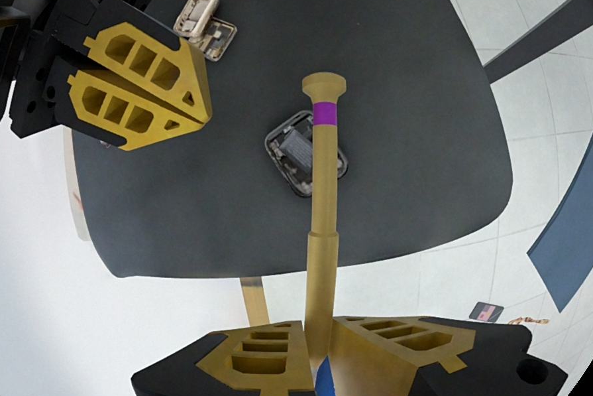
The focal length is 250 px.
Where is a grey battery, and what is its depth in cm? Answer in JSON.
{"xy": [299, 157], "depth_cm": 14.1}
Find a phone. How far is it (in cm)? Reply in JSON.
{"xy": [482, 310], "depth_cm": 59.5}
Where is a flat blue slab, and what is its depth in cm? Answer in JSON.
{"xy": [542, 254], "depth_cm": 51.5}
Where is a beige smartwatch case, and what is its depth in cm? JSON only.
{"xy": [205, 5], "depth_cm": 16.6}
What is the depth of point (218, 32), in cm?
16.7
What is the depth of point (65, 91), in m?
0.07
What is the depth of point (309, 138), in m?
0.15
